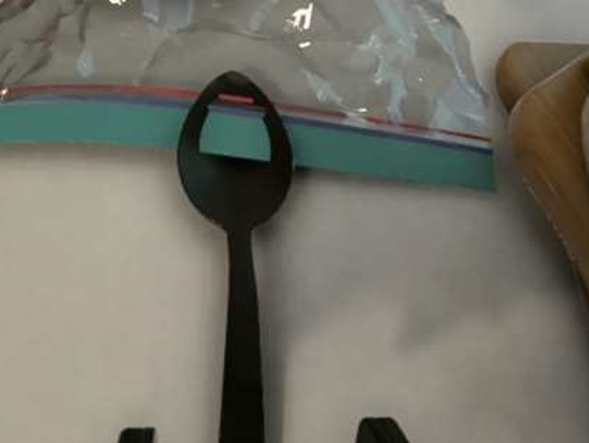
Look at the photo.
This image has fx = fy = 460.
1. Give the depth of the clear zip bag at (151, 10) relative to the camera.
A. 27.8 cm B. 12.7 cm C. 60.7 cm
B
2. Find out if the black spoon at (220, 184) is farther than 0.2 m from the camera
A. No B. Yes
A
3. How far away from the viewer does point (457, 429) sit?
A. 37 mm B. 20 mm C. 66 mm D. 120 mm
D
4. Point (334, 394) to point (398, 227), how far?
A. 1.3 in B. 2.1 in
B
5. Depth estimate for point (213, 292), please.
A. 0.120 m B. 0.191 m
A
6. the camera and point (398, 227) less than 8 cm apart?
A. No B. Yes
A
